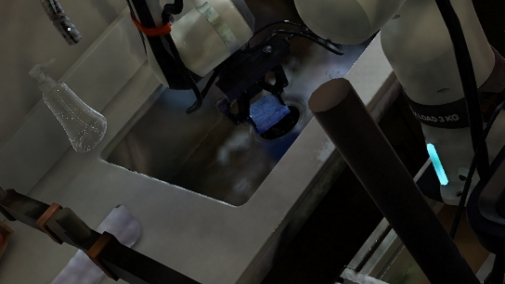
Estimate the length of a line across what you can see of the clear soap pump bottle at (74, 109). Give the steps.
Physical size ≈ 14.1 cm
Opposite edges: (56, 80), (96, 144)
Size in pixels = √((96 - 56)² + (144 - 80)²) = 75 px
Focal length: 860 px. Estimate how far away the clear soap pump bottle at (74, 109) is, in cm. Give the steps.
Depth = focal length × physical size / size in pixels = 860 × 14.1 / 75 = 161.7 cm
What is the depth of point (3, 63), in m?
1.580
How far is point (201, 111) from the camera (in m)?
1.718
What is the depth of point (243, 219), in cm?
124.7
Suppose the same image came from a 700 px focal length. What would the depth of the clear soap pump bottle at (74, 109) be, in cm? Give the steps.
Depth = focal length × physical size / size in pixels = 700 × 14.1 / 75 = 131.6 cm
